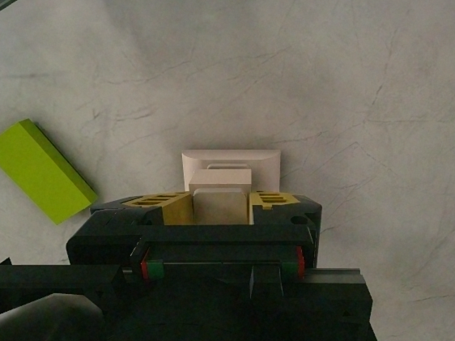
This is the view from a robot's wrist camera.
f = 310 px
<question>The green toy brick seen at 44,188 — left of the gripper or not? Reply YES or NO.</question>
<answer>YES</answer>
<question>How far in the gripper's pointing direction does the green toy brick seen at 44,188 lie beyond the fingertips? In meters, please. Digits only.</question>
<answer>0.022</answer>
